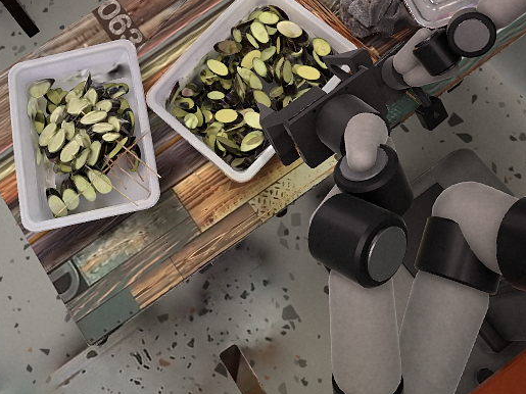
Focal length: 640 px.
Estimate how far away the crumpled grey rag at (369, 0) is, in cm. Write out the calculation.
Actual span: about 11.1 cm
Edges: (340, 0), (399, 0)
Apparent span = 399 - 340 = 59 px
Distance from the camera = focal length * actual span / apparent span = 640 * 11.1 / 59 = 120.4 cm
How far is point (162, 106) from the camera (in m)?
1.16
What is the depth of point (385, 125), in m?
0.59
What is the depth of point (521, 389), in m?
1.24
